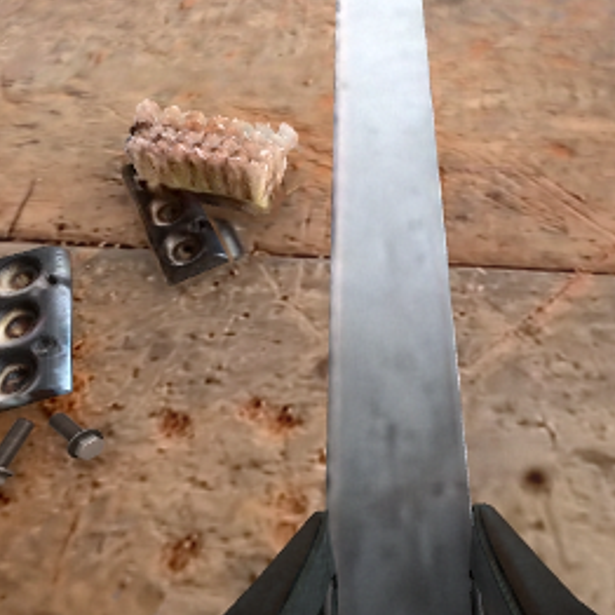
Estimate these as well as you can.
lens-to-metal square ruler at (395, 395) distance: 100 mm.
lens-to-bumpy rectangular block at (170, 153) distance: 259 mm.
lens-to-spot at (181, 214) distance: 271 mm.
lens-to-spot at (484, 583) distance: 67 mm.
